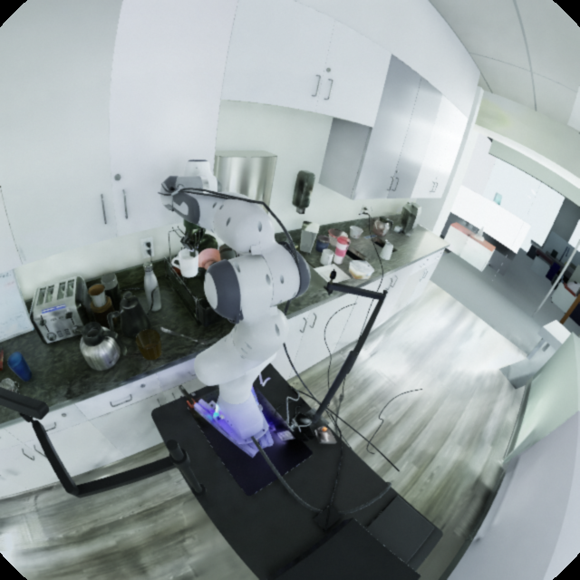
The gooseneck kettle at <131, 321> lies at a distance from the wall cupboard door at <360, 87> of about 1.578 m.
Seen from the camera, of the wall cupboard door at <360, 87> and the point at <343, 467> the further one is the wall cupboard door at <360, 87>.
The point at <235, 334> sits 0.563 m from the camera.
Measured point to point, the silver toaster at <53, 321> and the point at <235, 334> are 0.959 m apart.
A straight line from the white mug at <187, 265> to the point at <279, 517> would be 0.948 m long.
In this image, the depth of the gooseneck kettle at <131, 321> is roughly 1.016 m.
